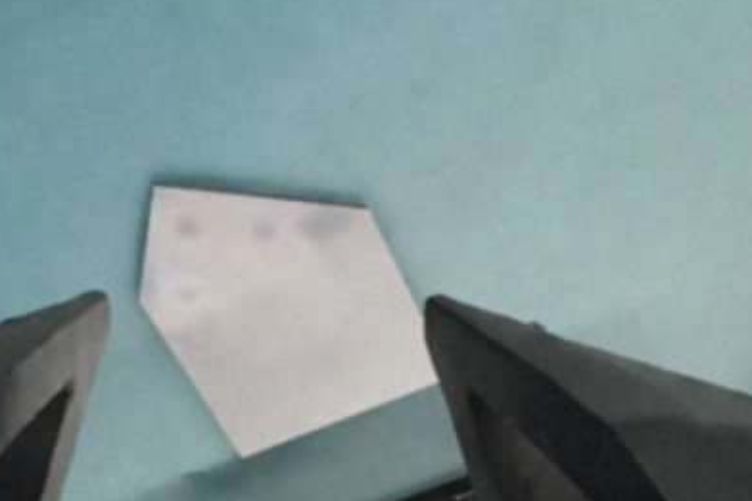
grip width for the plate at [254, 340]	0.067 meters.
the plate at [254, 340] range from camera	0.232 meters.
